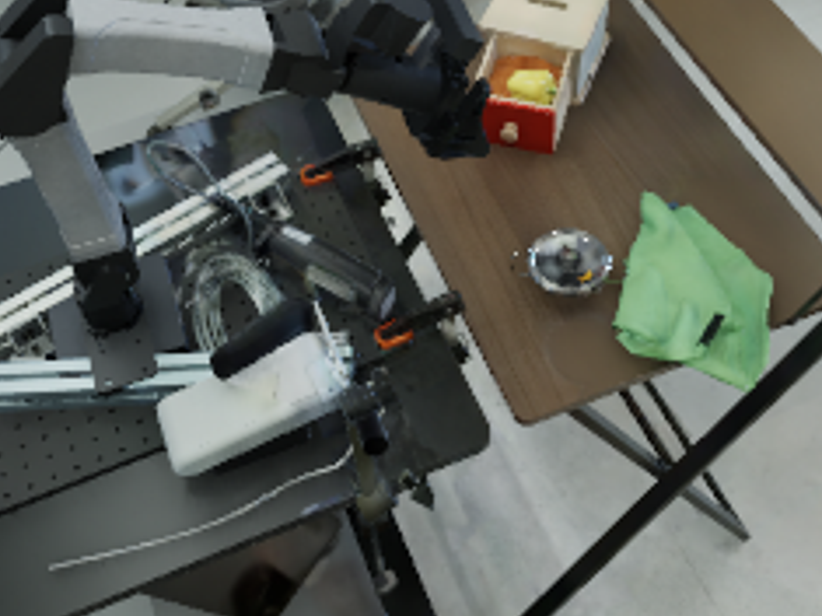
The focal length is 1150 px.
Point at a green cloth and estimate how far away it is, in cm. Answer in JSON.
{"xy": [715, 302], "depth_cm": 136.1}
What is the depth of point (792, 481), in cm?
197.9
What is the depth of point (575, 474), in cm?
200.8
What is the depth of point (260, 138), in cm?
155.1
